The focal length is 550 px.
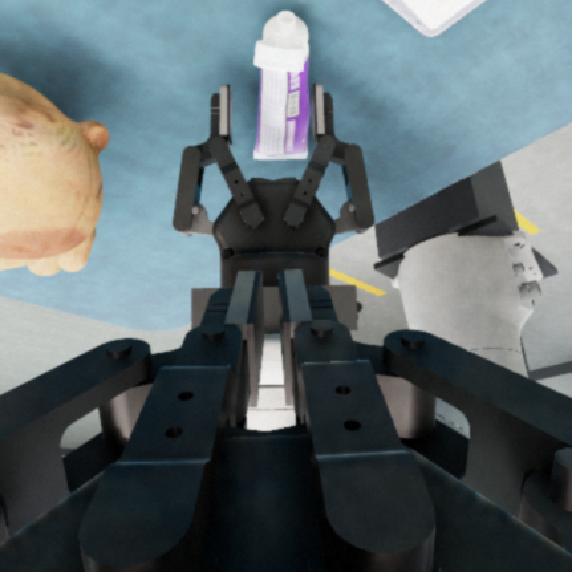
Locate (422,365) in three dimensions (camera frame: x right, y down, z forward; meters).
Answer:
(0.026, 0.015, 0.103)

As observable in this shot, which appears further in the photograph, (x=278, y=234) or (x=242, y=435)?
(x=278, y=234)

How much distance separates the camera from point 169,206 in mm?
577

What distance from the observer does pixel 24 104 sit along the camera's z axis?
331 millimetres

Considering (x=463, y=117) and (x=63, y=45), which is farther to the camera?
(x=463, y=117)

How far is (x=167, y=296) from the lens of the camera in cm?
78.9

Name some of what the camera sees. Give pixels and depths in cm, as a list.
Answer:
- toothpaste tube [276, 114]: 41.2 cm
- tan capybara plush [32, 183]: 32.5 cm

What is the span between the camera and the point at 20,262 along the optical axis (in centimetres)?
43.9

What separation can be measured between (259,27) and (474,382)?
344 millimetres

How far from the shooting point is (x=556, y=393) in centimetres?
9.4

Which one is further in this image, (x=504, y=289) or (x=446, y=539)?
(x=504, y=289)

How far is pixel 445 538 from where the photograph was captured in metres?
0.068

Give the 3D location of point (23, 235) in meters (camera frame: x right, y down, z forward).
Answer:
(-0.162, -0.032, 0.340)

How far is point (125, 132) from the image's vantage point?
18.46 inches

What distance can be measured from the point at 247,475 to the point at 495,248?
24.52 inches

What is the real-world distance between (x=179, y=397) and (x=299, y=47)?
307 millimetres

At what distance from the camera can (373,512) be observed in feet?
0.200

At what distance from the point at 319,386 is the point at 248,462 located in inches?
0.63
